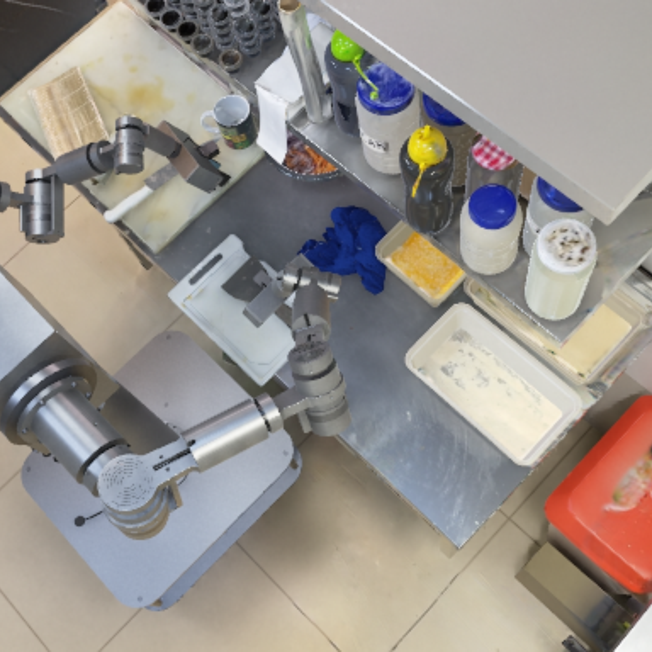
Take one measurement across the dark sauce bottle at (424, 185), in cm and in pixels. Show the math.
Real size ~ 7.3 cm
Edge pixels: (404, 185), (451, 185)
Size in pixels = 451 - 404 = 47 px
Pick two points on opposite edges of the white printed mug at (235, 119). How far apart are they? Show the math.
Real size ~ 9.4 cm
Edge pixels: (220, 135), (249, 107)
Size in pixels = sqrt((249 - 220)**2 + (135 - 107)**2) = 40 px
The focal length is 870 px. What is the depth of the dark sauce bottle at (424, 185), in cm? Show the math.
Depth = focal length * real size / size in pixels = 870 * 7.3 / 47 = 135.1 cm
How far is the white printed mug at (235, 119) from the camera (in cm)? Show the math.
Depth = focal length * real size / size in pixels = 870 * 9.4 / 40 = 204.4 cm
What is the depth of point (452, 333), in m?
1.777
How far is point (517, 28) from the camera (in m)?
1.081
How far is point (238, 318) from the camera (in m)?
1.846
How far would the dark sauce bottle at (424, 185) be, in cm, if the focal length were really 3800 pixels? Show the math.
Depth = focal length * real size / size in pixels = 3800 * 7.3 / 47 = 590.2 cm
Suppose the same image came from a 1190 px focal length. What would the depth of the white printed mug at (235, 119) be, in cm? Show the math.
Depth = focal length * real size / size in pixels = 1190 * 9.4 / 40 = 279.6 cm
